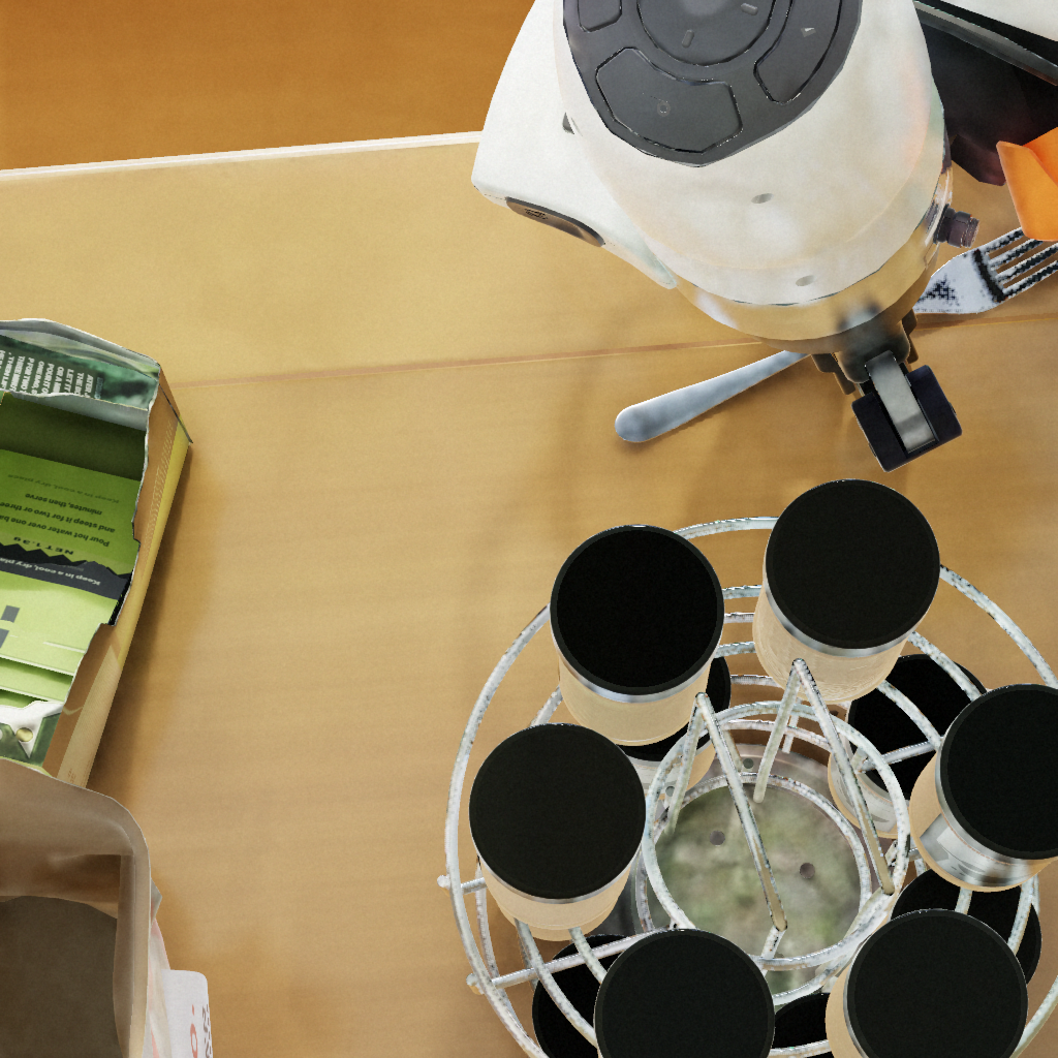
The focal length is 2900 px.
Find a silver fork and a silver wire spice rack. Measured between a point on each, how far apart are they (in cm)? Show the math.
Silver fork: pixel (974, 294), depth: about 100.6 cm
Silver wire spice rack: pixel (804, 883), depth: about 95.1 cm
Difference across the image: about 20.8 cm
Depth difference = 100.6 - 95.1 = 5.5 cm
Total distance = sqrt(difference across the image^2 + depth difference^2) = sqrt(20.8^2 + 5.5^2) = 21.5 cm
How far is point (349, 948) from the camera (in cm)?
96.0
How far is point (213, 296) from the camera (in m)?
1.014
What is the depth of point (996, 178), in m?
0.817
